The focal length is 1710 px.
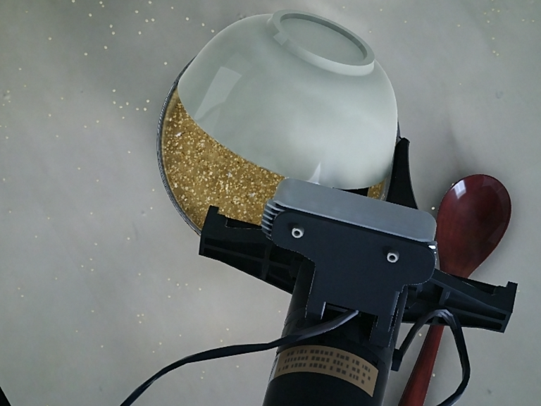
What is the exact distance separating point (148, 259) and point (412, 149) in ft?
0.568

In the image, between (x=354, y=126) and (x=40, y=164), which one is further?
(x=40, y=164)

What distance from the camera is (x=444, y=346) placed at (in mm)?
1015

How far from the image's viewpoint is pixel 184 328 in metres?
1.014

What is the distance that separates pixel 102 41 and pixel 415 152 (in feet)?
0.663

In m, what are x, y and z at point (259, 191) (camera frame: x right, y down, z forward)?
(-0.006, -0.007, 0.981)

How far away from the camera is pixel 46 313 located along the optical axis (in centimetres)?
101.4

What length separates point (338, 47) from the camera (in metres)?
0.893

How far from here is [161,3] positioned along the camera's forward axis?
41.24 inches

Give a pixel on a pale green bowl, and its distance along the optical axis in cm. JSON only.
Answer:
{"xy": [303, 123], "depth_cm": 85.4}

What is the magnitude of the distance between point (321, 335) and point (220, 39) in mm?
169

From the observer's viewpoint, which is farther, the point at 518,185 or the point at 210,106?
the point at 518,185

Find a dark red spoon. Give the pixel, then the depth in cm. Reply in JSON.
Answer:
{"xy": [474, 211], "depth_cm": 102.3}

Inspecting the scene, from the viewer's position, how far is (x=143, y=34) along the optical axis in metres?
1.044

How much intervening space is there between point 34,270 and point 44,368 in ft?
0.194

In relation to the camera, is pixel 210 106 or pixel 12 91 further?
pixel 12 91

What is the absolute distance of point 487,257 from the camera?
40.35 inches

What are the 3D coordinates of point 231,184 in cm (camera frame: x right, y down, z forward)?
(-2.2, -1.1, 97.8)

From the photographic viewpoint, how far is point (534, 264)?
1.025 metres
